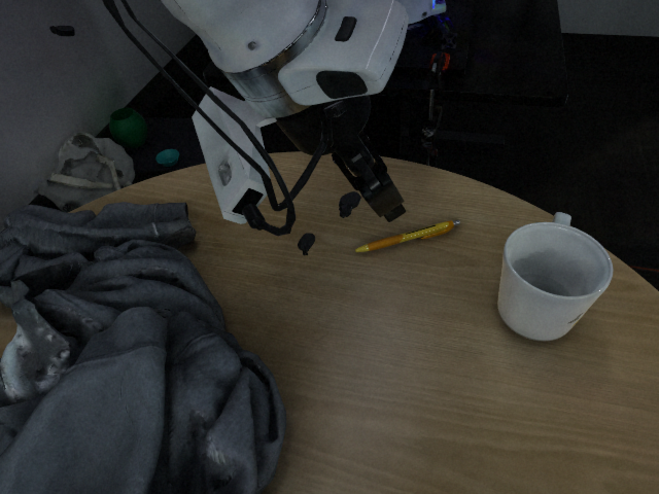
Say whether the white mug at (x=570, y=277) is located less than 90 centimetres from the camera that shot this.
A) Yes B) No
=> A) Yes
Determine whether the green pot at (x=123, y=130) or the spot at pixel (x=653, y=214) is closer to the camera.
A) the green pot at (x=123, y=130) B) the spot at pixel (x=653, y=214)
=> B) the spot at pixel (x=653, y=214)
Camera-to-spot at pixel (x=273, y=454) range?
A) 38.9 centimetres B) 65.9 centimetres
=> A) 38.9 centimetres
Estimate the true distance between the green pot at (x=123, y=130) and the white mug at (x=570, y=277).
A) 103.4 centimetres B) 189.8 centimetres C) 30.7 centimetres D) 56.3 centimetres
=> B) 189.8 centimetres
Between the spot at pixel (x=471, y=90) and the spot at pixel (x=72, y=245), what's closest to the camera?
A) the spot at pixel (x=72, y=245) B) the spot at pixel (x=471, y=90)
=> A) the spot at pixel (x=72, y=245)
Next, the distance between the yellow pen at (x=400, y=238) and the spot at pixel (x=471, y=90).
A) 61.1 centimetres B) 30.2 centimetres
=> B) 30.2 centimetres
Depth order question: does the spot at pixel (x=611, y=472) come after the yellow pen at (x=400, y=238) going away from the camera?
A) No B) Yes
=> A) No
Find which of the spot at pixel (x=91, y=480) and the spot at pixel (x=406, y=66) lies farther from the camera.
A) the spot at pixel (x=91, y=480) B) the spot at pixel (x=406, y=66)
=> B) the spot at pixel (x=406, y=66)
